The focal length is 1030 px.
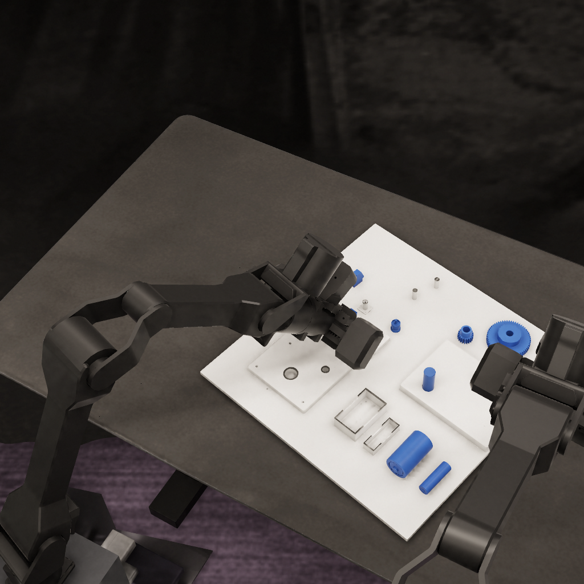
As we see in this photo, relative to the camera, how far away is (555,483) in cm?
135.7

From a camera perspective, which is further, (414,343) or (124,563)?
(124,563)

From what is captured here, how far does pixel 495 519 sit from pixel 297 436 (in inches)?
22.12

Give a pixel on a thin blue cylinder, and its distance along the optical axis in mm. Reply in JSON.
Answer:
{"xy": [439, 474], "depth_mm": 1348}

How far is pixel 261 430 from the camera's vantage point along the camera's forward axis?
1.427 metres

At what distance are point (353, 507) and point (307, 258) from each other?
0.335m

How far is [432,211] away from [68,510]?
2.547ft

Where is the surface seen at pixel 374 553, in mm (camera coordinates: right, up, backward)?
(105, -330, -1306)

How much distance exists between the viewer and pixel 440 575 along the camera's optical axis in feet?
4.213

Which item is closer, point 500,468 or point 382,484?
point 500,468

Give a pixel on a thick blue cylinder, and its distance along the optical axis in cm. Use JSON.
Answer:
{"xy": [419, 442], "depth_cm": 135.8}

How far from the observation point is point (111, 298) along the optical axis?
43.85 inches

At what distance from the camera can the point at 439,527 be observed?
0.863m

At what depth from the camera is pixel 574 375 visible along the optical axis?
40.93 inches

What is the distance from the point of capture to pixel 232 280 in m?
1.247

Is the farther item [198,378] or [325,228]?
[325,228]

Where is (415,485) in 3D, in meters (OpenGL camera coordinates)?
(0.162, -0.253, -1.356)

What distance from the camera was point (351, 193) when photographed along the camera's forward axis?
5.597 feet

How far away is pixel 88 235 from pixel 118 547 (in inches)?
28.69
